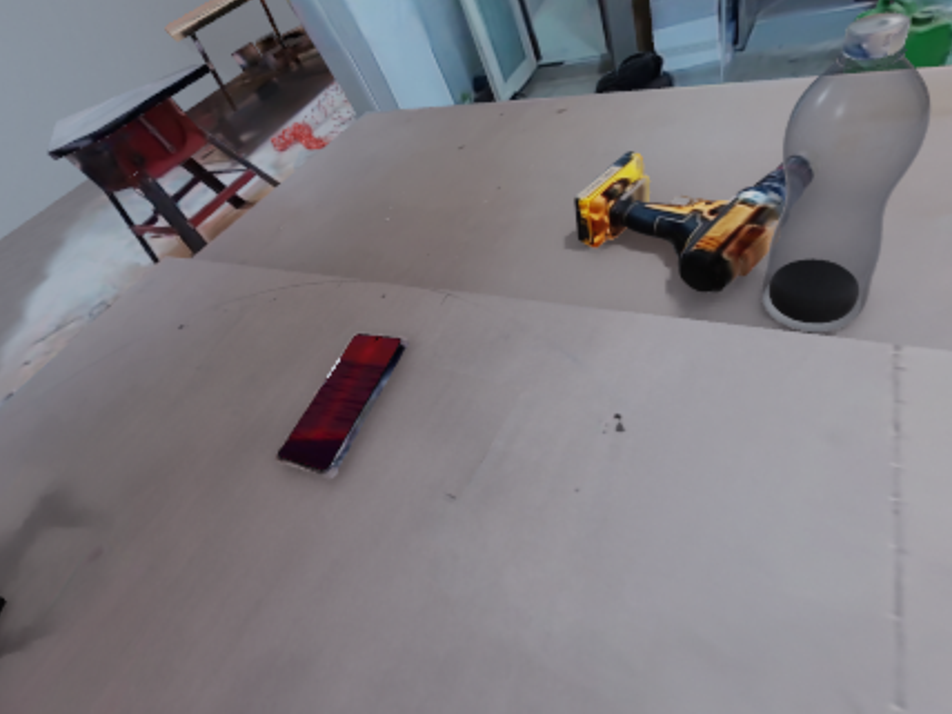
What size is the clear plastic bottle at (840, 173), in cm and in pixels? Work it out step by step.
Physical size ≈ 21.5 cm
Endpoints: (786, 324), (882, 58)
Size in the image = √((882 − 786)² + (324 − 58)²) = 283 px
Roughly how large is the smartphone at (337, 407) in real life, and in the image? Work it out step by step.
Physical size ≈ 16.8 cm
Endpoints: (303, 469), (379, 333)
Size in the image = √((379 − 303)² + (469 − 333)²) = 156 px
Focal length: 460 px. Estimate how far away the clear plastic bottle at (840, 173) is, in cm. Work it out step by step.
Distance = focal length × physical size ÷ size in the image = 460 × 21.5 ÷ 283 = 34.9 cm
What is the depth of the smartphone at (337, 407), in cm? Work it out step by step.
Distance = focal length × physical size ÷ size in the image = 460 × 16.8 ÷ 156 = 49.5 cm
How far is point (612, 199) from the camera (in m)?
0.536
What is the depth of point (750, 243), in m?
0.449
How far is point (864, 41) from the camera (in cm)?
26.3
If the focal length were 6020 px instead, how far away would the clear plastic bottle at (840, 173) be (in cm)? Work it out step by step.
Distance = focal length × physical size ÷ size in the image = 6020 × 21.5 ÷ 283 = 457.3 cm
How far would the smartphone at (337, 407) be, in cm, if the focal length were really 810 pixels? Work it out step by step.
Distance = focal length × physical size ÷ size in the image = 810 × 16.8 ÷ 156 = 87.2 cm
